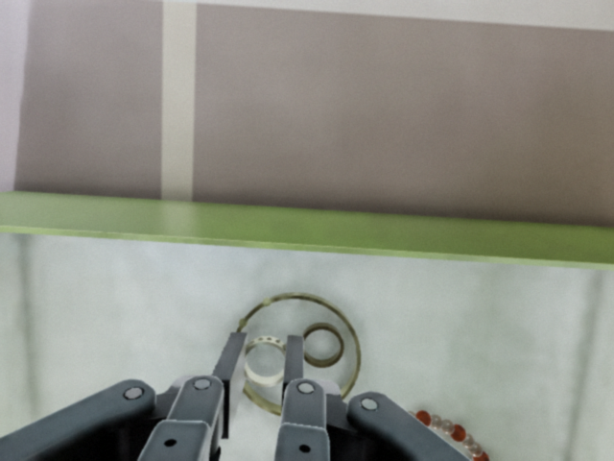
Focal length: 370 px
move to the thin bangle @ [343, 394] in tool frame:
right by 0.034 meters; down by 0.025 meters; forward by 0.012 meters
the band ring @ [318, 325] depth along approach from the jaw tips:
0.014 meters
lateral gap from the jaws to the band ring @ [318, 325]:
right by 0.023 meters
